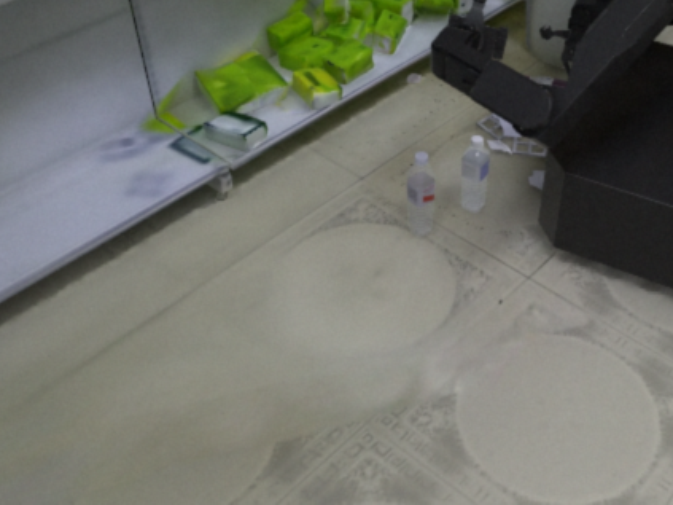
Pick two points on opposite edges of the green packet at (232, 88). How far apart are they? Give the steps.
Actual size ≈ 11.3 cm
Edge pixels: (205, 96), (251, 83)
Size in pixels = √((251 − 205)² + (96 − 83)²) = 48 px
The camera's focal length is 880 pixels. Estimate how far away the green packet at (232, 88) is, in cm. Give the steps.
Distance = focal length × actual size ÷ size in pixels = 880 × 11.3 ÷ 48 = 207.2 cm
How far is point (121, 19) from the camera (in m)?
1.905
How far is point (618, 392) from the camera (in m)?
1.677
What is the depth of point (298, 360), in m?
1.710
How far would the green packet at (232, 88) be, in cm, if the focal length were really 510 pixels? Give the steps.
Distance = focal length × actual size ÷ size in pixels = 510 × 11.3 ÷ 48 = 120.1 cm
